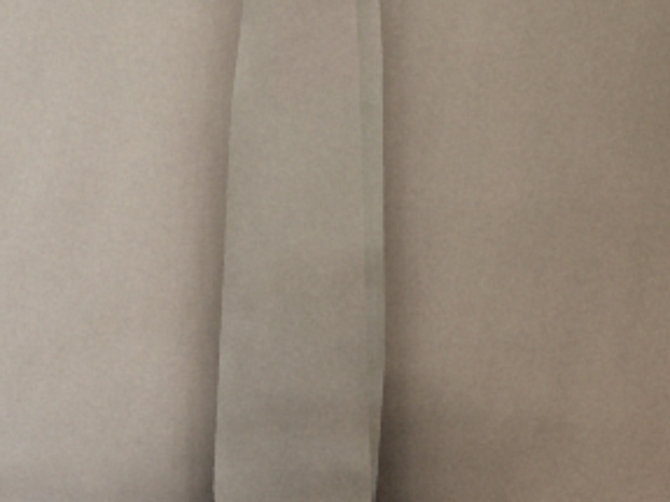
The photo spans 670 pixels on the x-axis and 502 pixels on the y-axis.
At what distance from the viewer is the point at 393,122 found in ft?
0.451

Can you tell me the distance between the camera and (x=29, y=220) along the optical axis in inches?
5.30

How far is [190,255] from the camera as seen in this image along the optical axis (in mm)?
134

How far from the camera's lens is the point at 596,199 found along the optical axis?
0.136 metres

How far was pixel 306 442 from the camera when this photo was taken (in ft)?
0.411

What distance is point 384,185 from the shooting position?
0.446 ft

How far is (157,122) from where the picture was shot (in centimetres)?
13.7

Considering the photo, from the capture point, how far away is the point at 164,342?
132 millimetres

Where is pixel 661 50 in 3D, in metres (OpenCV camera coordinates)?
(0.034, -0.021, 0.140)

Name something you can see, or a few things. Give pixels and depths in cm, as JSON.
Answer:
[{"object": "scissors", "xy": [276, 463], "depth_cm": 12.5}]
